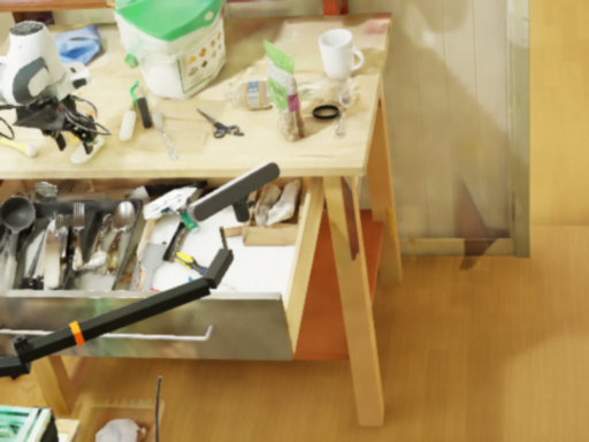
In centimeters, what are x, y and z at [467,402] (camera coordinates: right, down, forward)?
(46.7, 48.9, 317.6)

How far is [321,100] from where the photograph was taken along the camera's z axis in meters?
2.777

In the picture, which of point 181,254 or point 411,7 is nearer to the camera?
point 181,254

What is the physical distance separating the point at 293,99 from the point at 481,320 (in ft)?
3.668

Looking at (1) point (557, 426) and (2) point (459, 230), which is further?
(2) point (459, 230)

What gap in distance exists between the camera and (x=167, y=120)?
2.795 metres

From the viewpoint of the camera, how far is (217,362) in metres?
3.415

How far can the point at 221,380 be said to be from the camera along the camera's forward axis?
335.7 centimetres

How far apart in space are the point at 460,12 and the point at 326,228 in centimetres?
73.8

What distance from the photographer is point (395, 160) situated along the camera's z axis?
3438mm

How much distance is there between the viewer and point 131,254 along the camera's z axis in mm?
2726

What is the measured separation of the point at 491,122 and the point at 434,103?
0.172 m

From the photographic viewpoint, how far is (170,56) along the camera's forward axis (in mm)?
2743

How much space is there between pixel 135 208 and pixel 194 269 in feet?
0.901

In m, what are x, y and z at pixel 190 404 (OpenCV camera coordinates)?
(-0.292, 0.515, 3.302)

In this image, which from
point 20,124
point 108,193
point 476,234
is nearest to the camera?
point 20,124

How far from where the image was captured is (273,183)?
2.838 meters
